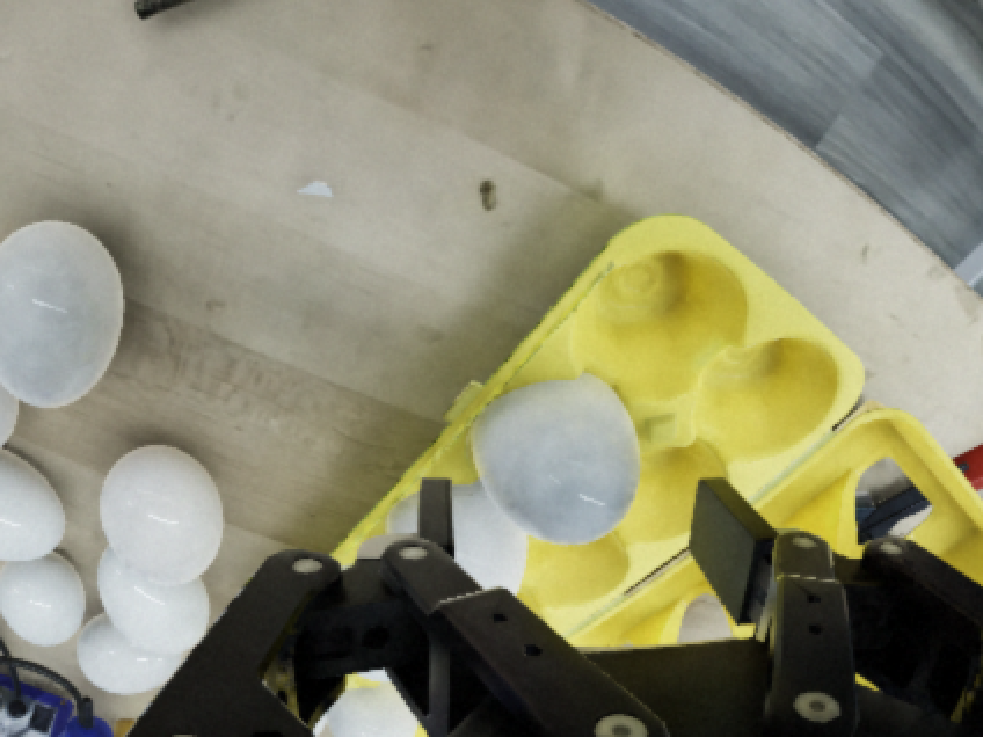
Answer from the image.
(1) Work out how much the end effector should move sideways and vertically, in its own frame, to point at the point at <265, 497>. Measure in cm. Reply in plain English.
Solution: The in-plane displacement from the gripper axis to the point at <265, 497> amounts to 10.3 centimetres left and 3.2 centimetres down.
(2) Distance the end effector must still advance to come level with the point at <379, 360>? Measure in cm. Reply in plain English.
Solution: The remaining forward travel before the fingers are even with the point at <379, 360> is 4.8 centimetres.
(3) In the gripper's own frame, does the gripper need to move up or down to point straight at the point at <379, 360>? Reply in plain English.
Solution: To aim directly at the point at <379, 360>, the end effector must shift, in its own frame, up.
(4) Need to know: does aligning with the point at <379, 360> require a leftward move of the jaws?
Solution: yes
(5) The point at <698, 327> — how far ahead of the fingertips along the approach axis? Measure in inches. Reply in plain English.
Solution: The along-axis distance from the fingertips to the point at <698, 327> works out to 0.9 inches.
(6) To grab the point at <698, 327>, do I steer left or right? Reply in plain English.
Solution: Relative to the gripper, the point at <698, 327> is on the right.
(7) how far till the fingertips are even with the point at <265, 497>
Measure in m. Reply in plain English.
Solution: Along where the gripper points, the separation between its tips and the point at <265, 497> is 0.078 metres.
